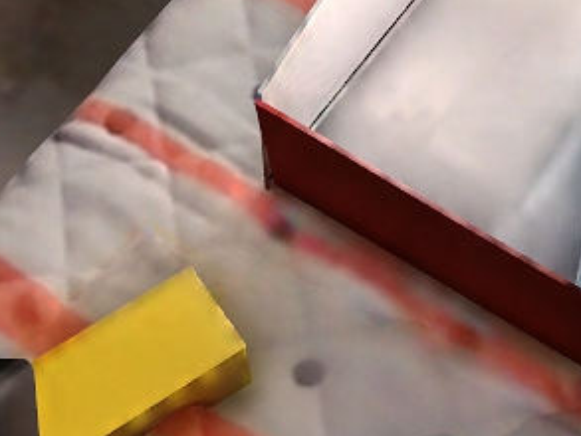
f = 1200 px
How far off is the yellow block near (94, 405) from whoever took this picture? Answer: 12.0in.
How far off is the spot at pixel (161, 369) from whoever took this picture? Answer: 12.2in.
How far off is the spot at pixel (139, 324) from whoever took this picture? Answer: 12.4in.
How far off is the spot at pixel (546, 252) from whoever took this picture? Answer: 13.6in.
